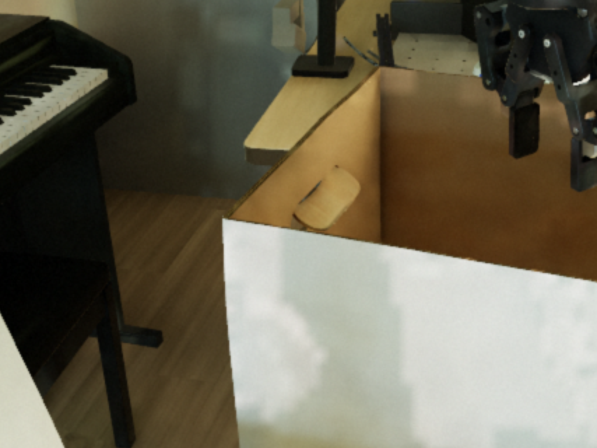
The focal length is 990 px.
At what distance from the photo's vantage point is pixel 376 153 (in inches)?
35.72

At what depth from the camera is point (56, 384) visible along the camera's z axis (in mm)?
2317

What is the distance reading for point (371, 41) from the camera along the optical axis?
1.566 metres

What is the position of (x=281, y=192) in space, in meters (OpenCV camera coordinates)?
(-0.012, -0.023, 0.709)

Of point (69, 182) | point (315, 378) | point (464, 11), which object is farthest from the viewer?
point (69, 182)

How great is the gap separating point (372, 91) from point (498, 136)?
0.117 meters

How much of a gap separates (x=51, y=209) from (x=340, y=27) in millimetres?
991

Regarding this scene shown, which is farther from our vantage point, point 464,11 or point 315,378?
point 464,11

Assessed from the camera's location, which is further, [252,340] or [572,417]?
[252,340]

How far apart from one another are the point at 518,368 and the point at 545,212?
31.6cm

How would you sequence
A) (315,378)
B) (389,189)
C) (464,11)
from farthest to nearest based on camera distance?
(464,11) → (389,189) → (315,378)

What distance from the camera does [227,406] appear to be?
221.6 cm

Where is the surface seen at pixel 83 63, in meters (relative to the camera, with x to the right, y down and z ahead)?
(-0.452, -0.336, 2.073)

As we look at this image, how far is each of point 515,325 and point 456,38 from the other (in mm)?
1016

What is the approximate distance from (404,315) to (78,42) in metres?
1.630

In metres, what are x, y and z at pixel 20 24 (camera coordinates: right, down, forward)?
(-0.580, -0.415, 2.058)

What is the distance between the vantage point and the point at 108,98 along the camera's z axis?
6.644 ft

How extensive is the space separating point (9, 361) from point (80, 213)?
2010 millimetres

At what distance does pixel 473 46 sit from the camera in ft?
4.878

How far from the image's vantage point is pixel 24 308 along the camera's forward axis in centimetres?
177.6

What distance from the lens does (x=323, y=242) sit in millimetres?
605

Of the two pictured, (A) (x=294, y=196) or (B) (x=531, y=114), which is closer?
(B) (x=531, y=114)

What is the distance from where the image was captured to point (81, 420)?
86.46 inches
